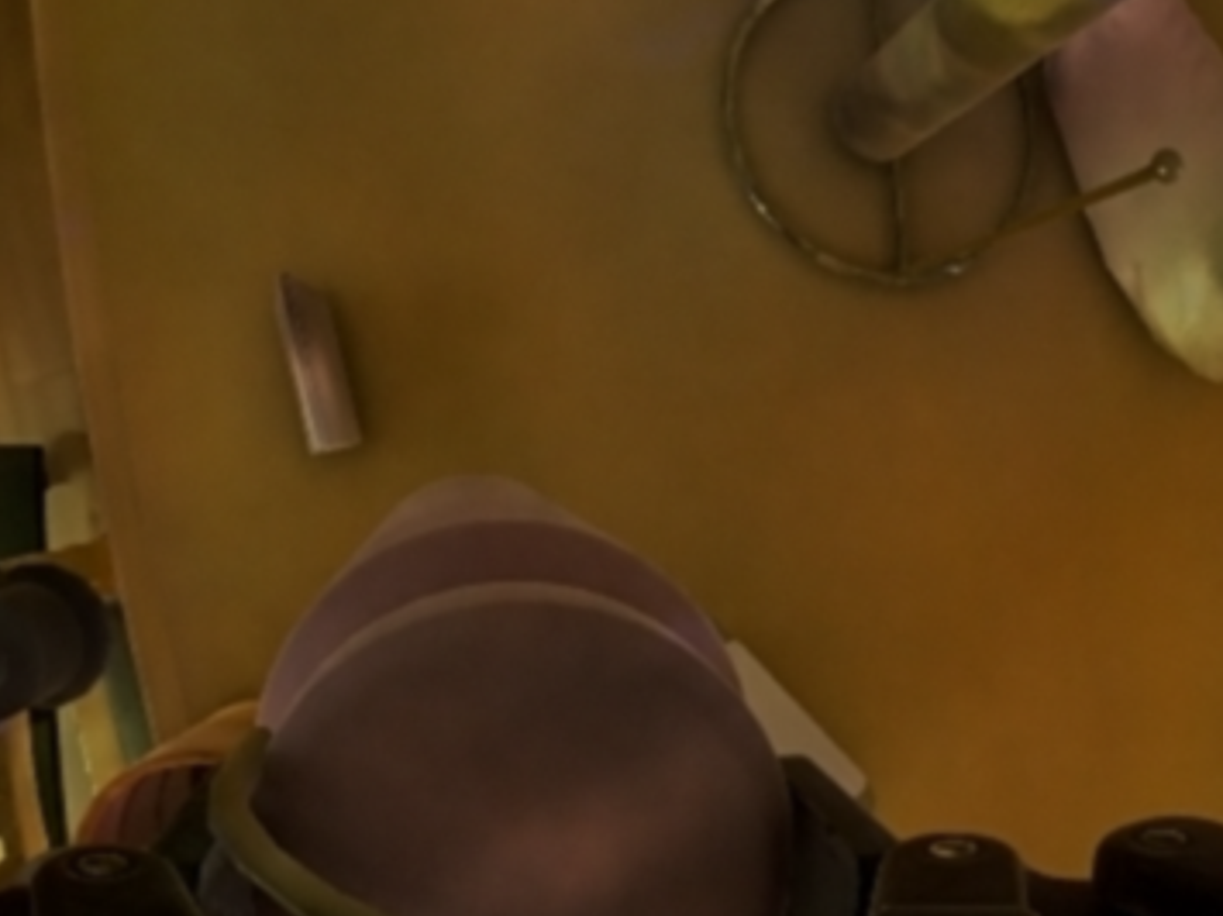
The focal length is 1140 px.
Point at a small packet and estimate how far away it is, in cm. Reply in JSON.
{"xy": [325, 411], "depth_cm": 43.3}
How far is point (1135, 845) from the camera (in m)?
0.077
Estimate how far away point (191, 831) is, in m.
0.099
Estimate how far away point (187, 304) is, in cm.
50.1
